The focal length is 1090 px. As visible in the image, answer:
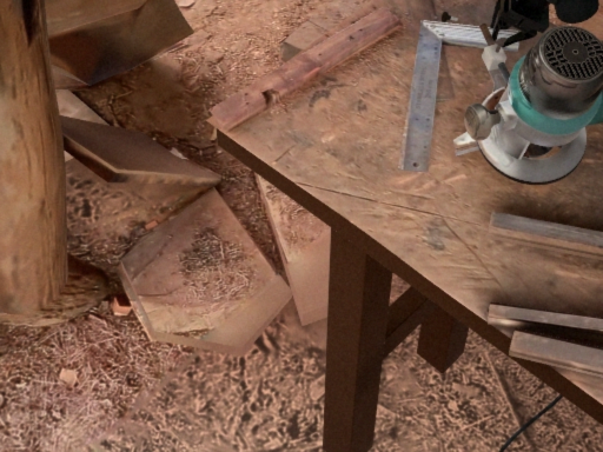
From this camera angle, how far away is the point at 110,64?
101.73 inches

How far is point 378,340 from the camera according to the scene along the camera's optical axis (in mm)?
1767

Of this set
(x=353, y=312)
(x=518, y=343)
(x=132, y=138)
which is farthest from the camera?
(x=132, y=138)

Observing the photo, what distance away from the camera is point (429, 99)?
154.9cm

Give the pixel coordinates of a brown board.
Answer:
[130, 165]

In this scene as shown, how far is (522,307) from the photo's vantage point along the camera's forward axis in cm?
130.9

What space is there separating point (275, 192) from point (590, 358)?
121.9 centimetres

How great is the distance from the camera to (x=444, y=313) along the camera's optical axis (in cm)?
203.2

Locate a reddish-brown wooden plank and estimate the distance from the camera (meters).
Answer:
[349,40], 1.614 meters

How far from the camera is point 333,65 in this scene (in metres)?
1.60

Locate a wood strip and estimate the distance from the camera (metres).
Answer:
[581,325], 1.286 metres

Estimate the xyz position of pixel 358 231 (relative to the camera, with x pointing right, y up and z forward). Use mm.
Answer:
(75, -7, 1433)

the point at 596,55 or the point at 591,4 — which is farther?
the point at 591,4

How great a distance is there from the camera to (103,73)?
8.617ft

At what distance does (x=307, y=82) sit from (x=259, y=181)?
856 millimetres

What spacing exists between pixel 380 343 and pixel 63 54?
40.83 inches

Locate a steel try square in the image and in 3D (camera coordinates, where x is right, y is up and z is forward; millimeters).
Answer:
[417,146], at (160, 109, 1496)

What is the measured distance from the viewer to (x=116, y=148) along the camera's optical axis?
86.87 inches

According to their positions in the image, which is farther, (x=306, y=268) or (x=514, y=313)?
(x=306, y=268)

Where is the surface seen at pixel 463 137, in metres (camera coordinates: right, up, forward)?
(0.220, 0.121, 1.478)

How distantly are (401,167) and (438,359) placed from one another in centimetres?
77.3
